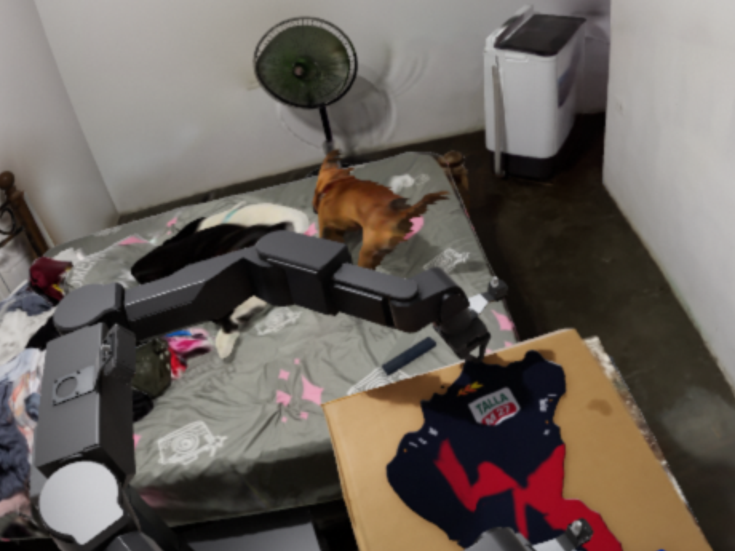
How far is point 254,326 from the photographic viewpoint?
1905 mm

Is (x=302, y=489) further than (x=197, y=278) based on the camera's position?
Yes

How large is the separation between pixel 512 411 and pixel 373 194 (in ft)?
3.17

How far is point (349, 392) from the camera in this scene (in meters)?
1.61

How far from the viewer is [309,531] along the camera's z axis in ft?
5.17

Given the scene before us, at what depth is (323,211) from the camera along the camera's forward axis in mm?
1915

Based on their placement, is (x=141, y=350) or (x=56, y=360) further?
(x=141, y=350)

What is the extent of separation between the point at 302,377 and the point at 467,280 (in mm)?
574

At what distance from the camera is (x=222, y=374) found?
69.78 inches

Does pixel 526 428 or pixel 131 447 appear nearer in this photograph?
pixel 131 447

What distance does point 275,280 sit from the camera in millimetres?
1046

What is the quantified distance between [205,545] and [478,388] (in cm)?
102.8

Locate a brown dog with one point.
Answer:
(350, 194)

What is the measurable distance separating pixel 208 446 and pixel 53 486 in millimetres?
875

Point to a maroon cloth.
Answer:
(48, 278)

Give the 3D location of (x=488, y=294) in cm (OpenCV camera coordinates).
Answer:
(20.6, 3.2, 103.4)

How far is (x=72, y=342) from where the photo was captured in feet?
3.02

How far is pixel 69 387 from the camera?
2.767ft

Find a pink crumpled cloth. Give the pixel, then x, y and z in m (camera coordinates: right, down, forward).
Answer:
(181, 344), at (-0.579, 0.203, 1.838)

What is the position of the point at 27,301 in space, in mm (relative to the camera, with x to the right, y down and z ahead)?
(-1091, 60, 1767)
